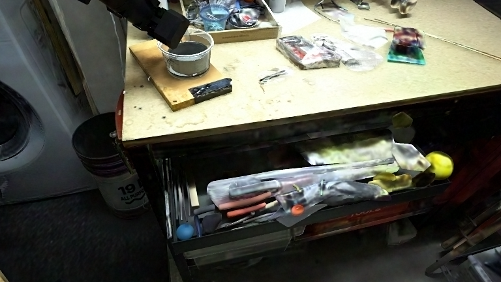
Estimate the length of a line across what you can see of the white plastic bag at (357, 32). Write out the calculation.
True span ~ 13.2 cm
Endpoints: (340, 27), (386, 43)
Apparent span = sqrt((386 - 340)**2 + (43 - 27)**2) = 49 px
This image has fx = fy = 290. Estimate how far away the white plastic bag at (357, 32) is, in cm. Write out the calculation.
Depth = focal length * true span / apparent span = 290 * 13.2 / 49 = 78.1 cm
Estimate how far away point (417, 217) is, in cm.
140.3
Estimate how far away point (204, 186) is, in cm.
70.9
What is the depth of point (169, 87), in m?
0.603
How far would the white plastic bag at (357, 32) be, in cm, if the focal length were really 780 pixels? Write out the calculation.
Depth = focal length * true span / apparent span = 780 * 13.2 / 49 = 210.1 cm
